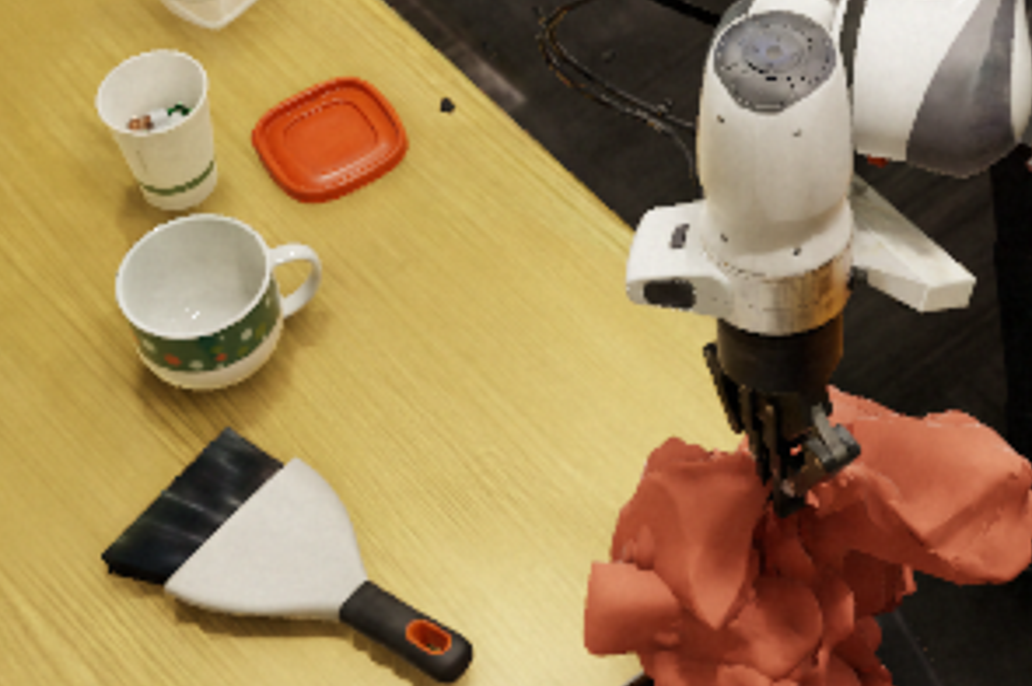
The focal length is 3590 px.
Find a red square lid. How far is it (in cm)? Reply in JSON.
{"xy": [320, 134], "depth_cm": 289.7}
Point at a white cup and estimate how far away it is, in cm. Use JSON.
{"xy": [166, 183], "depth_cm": 284.3}
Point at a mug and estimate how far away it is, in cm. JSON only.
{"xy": [211, 330], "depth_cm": 266.8}
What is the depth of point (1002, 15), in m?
2.053
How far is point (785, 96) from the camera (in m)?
1.981
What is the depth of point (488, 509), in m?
2.629
